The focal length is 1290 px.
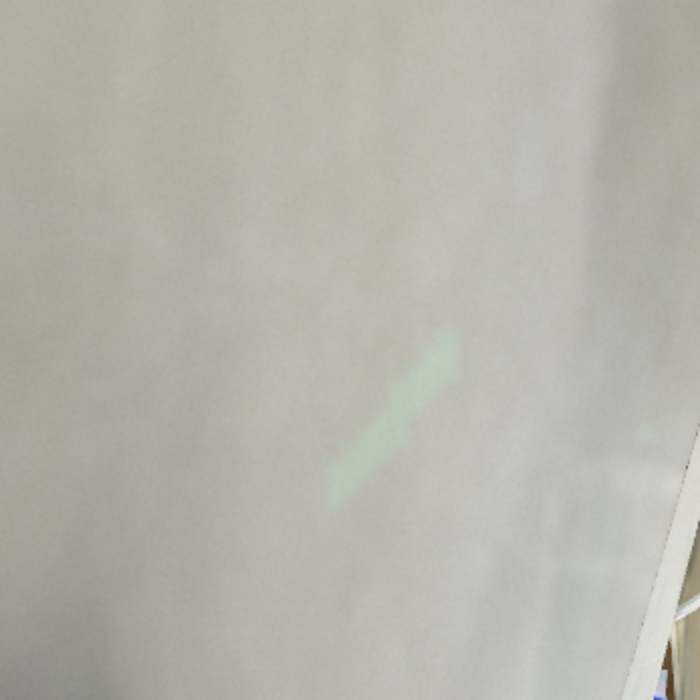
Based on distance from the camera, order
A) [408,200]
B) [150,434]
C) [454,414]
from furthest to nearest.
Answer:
1. [454,414]
2. [408,200]
3. [150,434]

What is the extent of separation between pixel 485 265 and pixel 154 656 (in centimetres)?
14.9

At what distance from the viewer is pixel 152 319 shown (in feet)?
0.528

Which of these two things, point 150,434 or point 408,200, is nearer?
point 150,434

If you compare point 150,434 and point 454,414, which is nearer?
point 150,434

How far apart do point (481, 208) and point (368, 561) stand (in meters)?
0.086

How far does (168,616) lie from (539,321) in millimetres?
204

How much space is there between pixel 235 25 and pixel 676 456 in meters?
0.622

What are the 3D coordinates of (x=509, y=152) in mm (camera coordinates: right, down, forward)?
(38, -47, 305)

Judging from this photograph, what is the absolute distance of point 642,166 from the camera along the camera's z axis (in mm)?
492

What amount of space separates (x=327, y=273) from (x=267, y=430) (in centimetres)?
2.9

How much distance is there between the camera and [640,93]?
466 millimetres

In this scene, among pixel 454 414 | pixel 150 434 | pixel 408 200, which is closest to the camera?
pixel 150 434

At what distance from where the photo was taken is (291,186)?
19.3 cm

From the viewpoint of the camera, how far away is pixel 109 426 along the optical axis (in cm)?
15.6

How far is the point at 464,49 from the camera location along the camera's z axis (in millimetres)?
261

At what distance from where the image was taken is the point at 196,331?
6.77 inches

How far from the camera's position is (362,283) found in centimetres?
22.6

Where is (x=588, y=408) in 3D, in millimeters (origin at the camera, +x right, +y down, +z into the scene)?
(84, 21, 451)

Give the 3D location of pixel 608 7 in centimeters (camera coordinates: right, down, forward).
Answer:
(8.0, -10.6, 39.0)

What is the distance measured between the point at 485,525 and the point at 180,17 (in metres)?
0.206

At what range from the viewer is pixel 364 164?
0.218 metres
